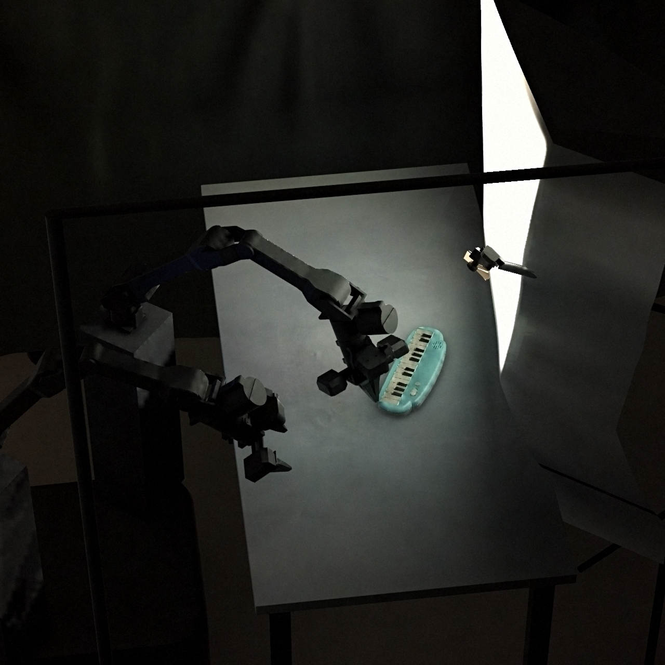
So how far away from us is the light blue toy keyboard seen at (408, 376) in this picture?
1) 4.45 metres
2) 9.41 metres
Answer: 1
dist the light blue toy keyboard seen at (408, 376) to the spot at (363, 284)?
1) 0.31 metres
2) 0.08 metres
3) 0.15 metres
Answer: 1
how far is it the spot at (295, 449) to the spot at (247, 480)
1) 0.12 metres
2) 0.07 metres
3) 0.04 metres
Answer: 1
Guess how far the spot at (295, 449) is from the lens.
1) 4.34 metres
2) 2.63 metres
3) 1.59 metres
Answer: 1
